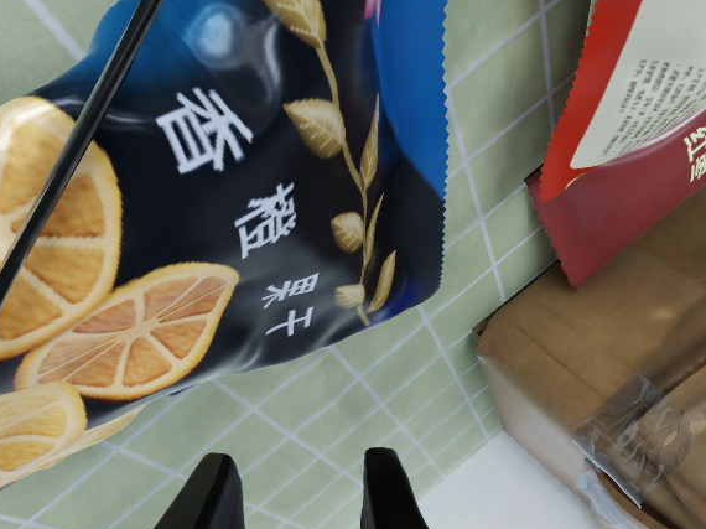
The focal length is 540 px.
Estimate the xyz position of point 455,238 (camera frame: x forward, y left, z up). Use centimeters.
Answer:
(26.2, -4.9, 1.2)

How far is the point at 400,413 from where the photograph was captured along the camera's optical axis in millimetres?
333

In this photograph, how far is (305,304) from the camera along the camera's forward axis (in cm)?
15.1

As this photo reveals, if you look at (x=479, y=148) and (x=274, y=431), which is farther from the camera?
(x=274, y=431)

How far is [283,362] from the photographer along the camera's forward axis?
0.168m

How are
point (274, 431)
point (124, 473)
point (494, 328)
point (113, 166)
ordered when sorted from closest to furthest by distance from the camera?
point (113, 166) → point (124, 473) → point (274, 431) → point (494, 328)

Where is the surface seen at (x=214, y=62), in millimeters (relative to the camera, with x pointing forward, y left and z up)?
(95, 24, 35)

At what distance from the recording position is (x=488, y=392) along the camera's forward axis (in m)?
0.387

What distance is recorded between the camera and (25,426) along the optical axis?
0.115 meters

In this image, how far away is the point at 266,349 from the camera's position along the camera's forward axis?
0.522 feet

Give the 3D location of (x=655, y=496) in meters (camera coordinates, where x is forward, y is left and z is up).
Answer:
(0.235, -0.132, -0.101)

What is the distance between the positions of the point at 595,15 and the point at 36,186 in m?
0.172

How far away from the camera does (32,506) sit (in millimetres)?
207

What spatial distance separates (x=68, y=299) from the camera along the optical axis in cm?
8.5

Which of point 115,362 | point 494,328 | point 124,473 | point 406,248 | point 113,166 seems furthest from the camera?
point 494,328

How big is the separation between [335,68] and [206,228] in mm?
40

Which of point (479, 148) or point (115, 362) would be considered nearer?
point (115, 362)

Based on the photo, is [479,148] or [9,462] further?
[479,148]

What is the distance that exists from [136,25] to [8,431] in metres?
0.091

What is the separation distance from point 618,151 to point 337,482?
25.0 centimetres

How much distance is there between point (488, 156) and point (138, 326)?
0.591ft

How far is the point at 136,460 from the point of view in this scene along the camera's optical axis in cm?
22.5

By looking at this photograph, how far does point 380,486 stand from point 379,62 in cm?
9.7
